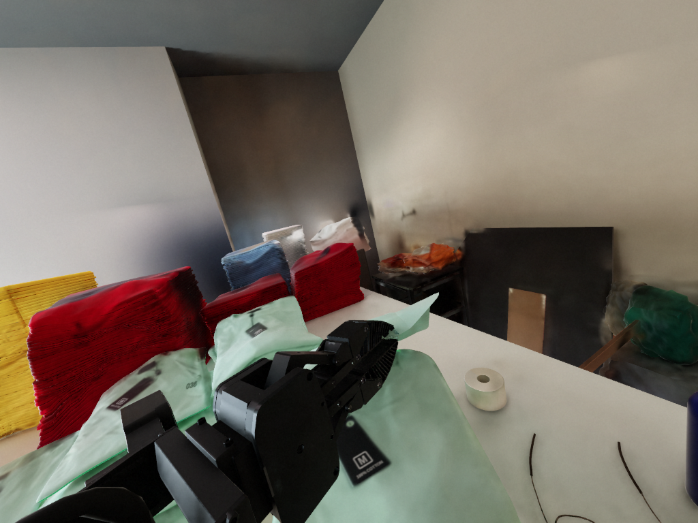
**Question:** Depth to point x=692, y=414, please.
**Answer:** Around 32.7 centimetres

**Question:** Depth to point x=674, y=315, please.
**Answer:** Around 102.6 centimetres

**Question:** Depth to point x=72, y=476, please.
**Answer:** Around 47.6 centimetres

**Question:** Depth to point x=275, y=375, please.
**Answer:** Around 17.3 centimetres

